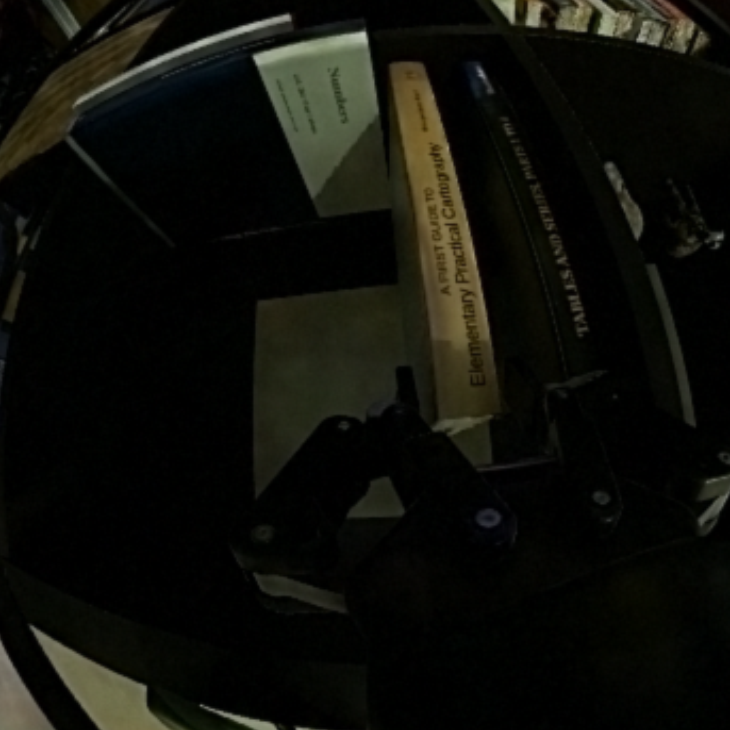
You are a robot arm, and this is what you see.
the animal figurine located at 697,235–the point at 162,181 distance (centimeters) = 54
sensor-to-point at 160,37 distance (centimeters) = 28
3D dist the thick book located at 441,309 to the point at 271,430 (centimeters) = 45
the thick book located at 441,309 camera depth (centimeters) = 16
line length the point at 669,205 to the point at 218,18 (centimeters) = 71
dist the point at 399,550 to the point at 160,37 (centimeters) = 53
